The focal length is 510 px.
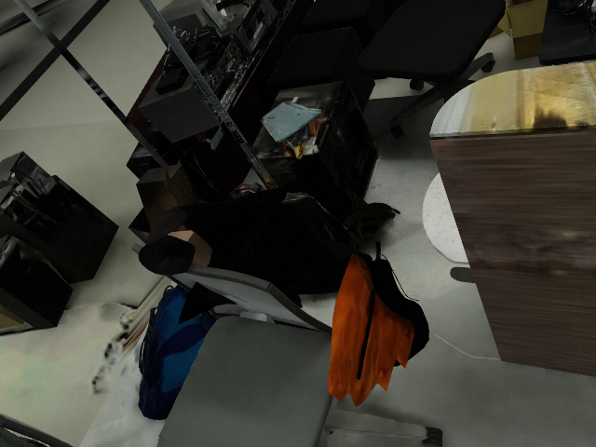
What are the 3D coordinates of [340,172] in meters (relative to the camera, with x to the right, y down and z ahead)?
(0.179, -0.214, 2.147)

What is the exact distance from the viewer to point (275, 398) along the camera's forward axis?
1322mm

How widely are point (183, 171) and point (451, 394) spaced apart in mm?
1264

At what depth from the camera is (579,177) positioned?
870mm

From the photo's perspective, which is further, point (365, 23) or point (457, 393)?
point (365, 23)

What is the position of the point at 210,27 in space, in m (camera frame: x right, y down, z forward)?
(-0.317, -0.713, 1.854)

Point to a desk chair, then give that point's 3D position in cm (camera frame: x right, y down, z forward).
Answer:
(240, 385), at (-15.6, 44.0, 138.8)

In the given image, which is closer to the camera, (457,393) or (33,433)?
(33,433)

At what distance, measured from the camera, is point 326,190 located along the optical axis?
2.063 meters

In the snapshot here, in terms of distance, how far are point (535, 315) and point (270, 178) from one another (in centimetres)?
113.9

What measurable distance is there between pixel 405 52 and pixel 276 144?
618mm

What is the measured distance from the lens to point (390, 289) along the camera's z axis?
1215 millimetres

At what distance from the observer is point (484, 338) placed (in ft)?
5.467

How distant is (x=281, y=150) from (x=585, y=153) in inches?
51.16

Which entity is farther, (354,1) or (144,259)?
(354,1)

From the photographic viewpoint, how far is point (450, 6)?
6.706 ft

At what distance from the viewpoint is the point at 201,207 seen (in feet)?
4.336

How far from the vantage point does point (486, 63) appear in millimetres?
2396
